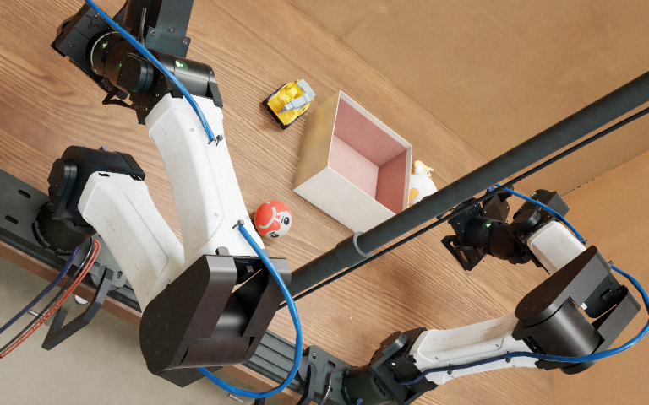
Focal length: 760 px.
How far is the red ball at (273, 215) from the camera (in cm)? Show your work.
Real size ~ 6.0 cm
Opposite edges: (273, 200), (273, 238)
Apparent size = 238 - 200 = 38 px
Depth = focal length * real size / apparent size = 760 * 6.0 / 38 = 120.0 cm
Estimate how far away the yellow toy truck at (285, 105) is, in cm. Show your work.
Real size ~ 8.6 cm
Opposite edges: (272, 116), (310, 86)
Apparent size = sqrt((310 - 272)**2 + (116 - 86)**2) = 48 px
Depth = focal length * real size / apparent size = 760 * 8.6 / 48 = 136.2 cm
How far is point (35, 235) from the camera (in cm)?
89.0
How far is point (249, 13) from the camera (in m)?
1.428
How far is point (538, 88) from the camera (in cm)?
163.4
